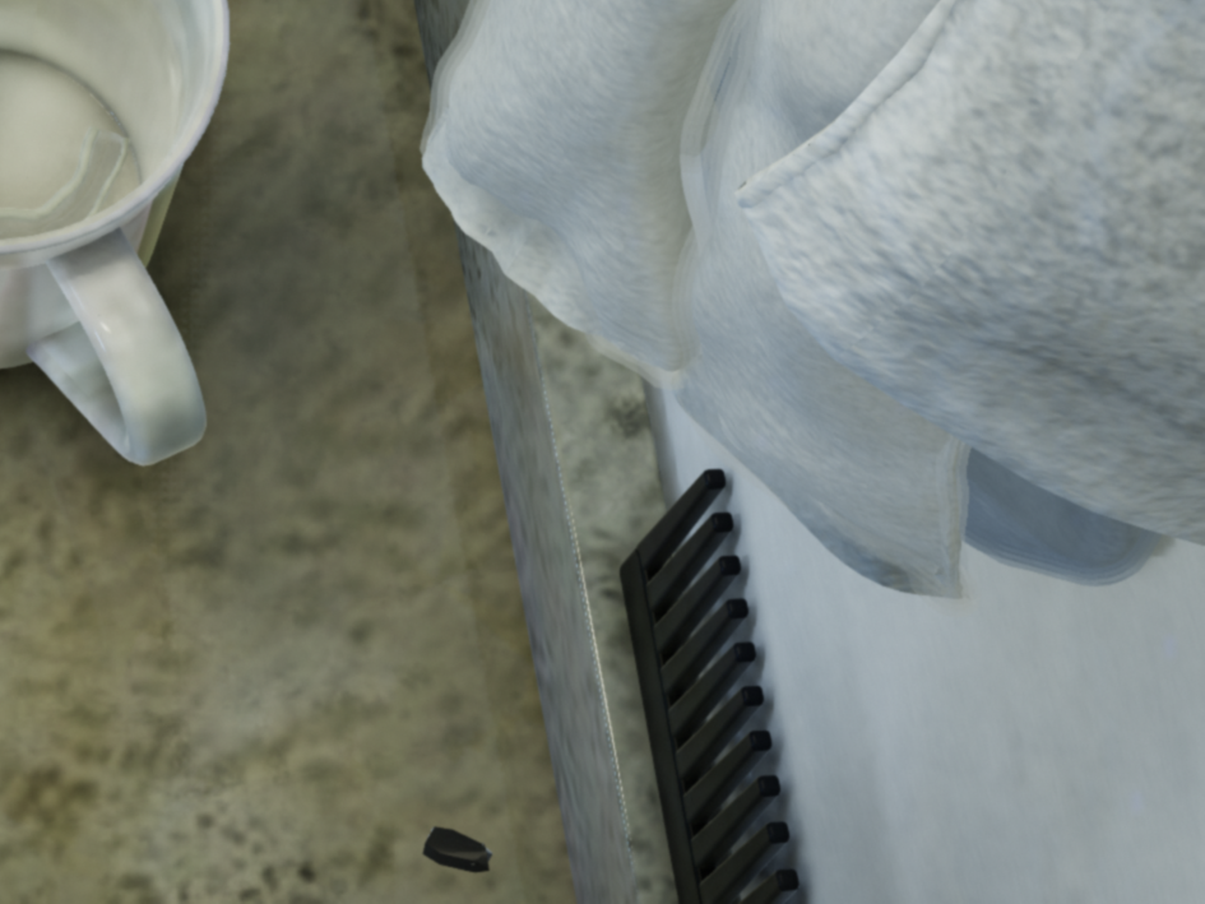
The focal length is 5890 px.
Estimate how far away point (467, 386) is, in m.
1.218
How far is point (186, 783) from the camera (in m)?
1.188
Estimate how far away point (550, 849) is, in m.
1.190
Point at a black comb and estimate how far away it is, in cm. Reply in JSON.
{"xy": [680, 796], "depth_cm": 110.3}
